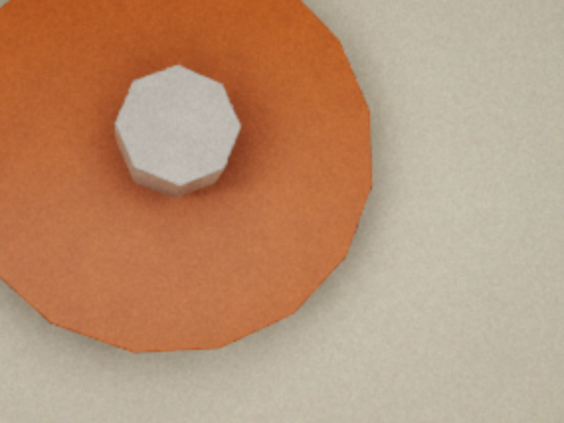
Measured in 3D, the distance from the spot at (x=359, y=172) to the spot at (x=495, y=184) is 3.4 cm.
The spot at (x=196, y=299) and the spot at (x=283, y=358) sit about 2.3 cm from each other.
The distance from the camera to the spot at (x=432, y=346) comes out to 15.4 cm.
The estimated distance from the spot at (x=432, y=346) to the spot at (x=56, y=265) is 7.3 cm.
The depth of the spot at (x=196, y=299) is 13.6 cm.
